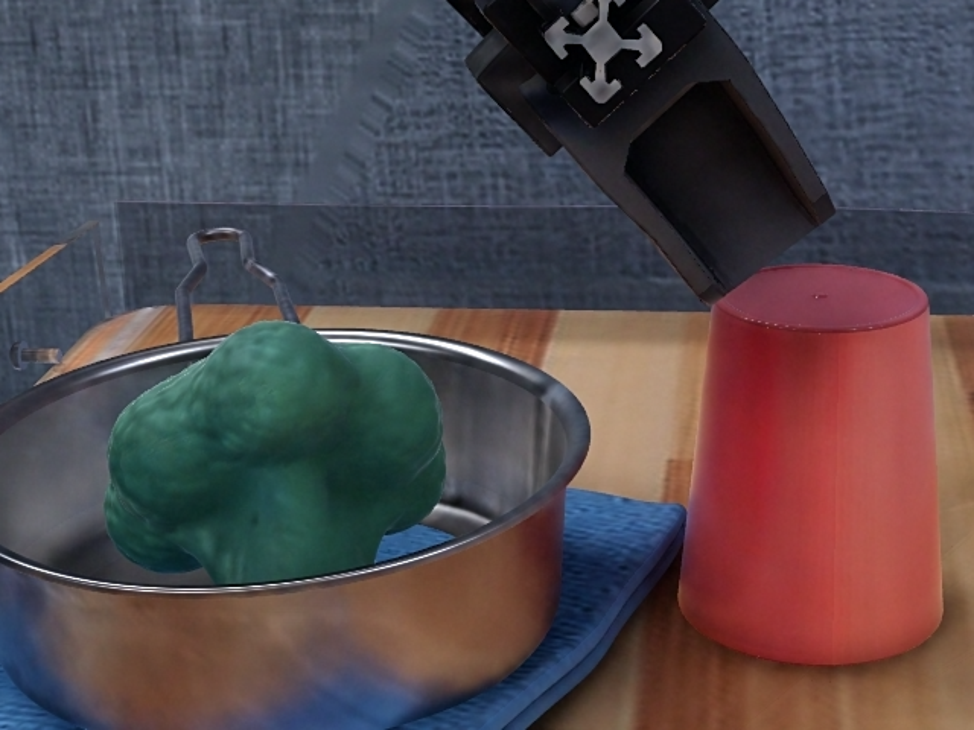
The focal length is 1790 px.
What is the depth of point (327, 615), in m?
0.229
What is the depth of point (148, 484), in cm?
24.6
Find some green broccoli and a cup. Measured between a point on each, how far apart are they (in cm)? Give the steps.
Green broccoli: at (276, 496), depth ≈ 24.6 cm
Cup: at (834, 563), depth ≈ 26.9 cm
Gap in the image plane ≈ 8.2 cm
Depth gap = 26.9 - 24.6 = 2.3 cm
Total distance = √(gap in the image plane² + depth gap²) = √(8.2² + 2.3²) = 8.5 cm
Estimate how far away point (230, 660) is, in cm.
23.0
